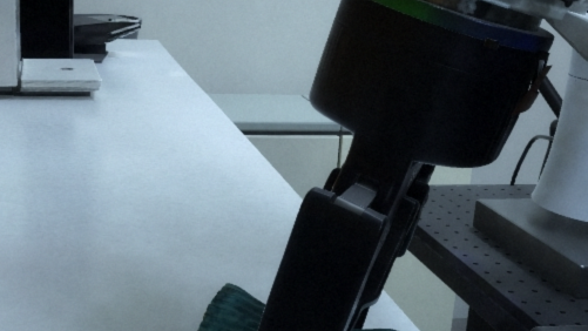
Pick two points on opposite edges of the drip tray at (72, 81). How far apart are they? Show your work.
True span ~ 9.8 cm
Opposite edges: (19, 75), (98, 75)
Span in pixels = 98 - 19 = 79 px
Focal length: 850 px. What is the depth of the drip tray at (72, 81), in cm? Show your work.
Depth = focal length * true span / span in pixels = 850 * 9.8 / 79 = 105.4 cm
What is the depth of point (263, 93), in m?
2.244
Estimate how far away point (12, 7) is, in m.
1.006
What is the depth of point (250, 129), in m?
1.883
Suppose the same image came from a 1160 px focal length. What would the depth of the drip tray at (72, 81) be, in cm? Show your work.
Depth = focal length * true span / span in pixels = 1160 * 9.8 / 79 = 143.9 cm
